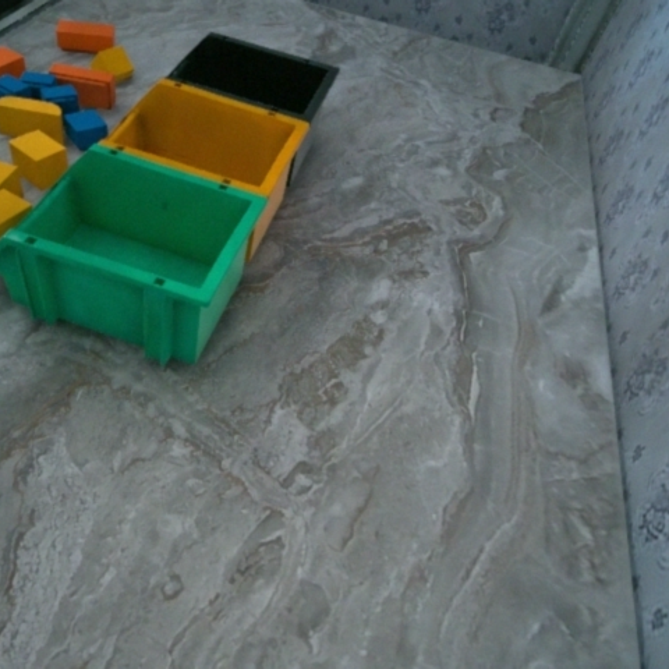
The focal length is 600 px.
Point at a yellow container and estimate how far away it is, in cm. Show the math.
Pixel: (265, 148)
Opposite edges: (150, 90), (282, 197)
Span in the image = √((282 − 150)² + (197 − 90)²) = 170 px
Actual span ≈ 15.3 cm
Distance = focal length × actual span ÷ span in the image = 600 × 15.3 ÷ 170 = 54.0 cm
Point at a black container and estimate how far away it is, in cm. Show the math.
Pixel: (218, 70)
Opposite edges: (207, 34), (316, 130)
Span in the image = √((316 − 207)² + (130 − 34)²) = 145 px
Actual span ≈ 14.8 cm
Distance = focal length × actual span ÷ span in the image = 600 × 14.8 ÷ 145 = 61.2 cm
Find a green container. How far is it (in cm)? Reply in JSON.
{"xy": [103, 226], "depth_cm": 50.8}
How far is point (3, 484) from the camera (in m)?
0.359
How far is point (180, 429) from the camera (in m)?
0.400
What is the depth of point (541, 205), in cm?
63.4
